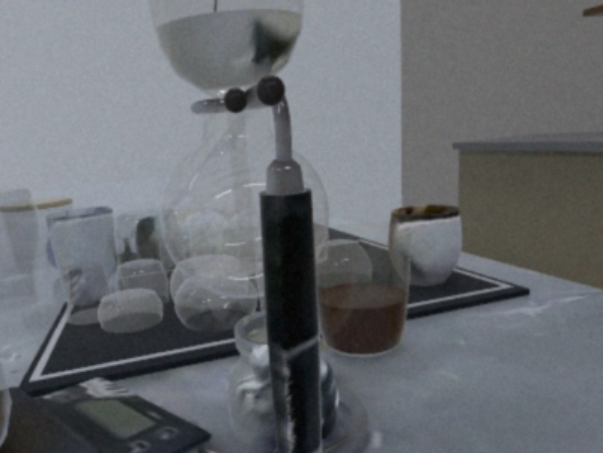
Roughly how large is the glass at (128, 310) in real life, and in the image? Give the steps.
True span ≈ 5.8 cm
Endpoints: (97, 310), (162, 310)
Apparent span = 162 - 97 = 65 px
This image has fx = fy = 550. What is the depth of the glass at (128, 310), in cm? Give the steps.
Distance = focal length × true span / apparent span = 550 × 5.8 / 65 = 49.1 cm
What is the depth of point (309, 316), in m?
0.245
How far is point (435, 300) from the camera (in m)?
0.501
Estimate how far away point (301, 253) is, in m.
0.236
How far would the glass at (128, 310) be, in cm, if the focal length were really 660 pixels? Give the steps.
Distance = focal length × true span / apparent span = 660 × 5.8 / 65 = 58.9 cm
